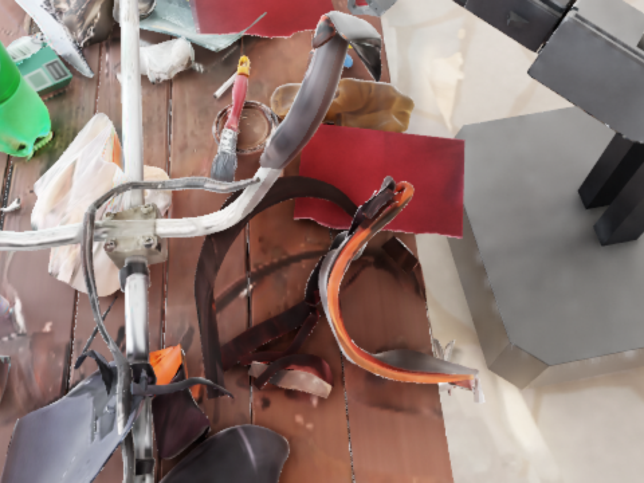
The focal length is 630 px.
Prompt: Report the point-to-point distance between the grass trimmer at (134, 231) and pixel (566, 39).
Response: 50.3 cm

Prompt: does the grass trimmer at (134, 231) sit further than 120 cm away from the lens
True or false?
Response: False

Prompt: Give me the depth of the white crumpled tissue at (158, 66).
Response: It's 91.7 cm away.

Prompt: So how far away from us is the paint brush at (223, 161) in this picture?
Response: That's 74.1 cm.

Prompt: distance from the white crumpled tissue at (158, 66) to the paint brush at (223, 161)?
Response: Straight line: 26.7 cm.

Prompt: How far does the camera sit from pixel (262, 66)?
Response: Close to 95.9 cm.

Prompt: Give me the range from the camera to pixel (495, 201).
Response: Its depth is about 144.3 cm.

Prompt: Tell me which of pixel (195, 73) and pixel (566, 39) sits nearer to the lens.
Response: Pixel (566, 39) is closer to the camera.

